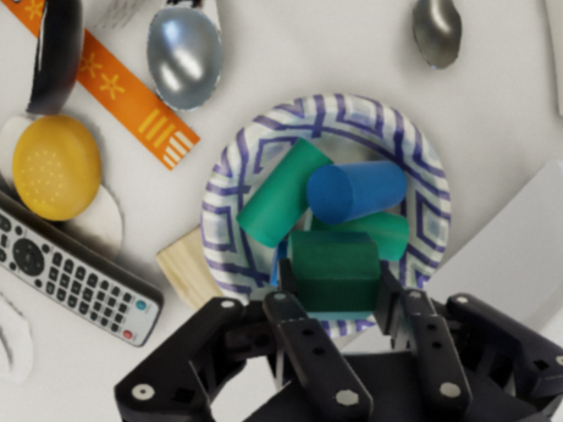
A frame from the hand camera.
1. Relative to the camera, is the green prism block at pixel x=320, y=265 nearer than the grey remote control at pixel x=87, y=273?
Yes
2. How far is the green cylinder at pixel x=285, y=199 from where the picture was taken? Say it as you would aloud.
One hundred eighty-three millimetres
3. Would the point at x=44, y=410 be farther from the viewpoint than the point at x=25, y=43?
Yes
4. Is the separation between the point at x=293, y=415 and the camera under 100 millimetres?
Yes
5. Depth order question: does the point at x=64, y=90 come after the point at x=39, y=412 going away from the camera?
No
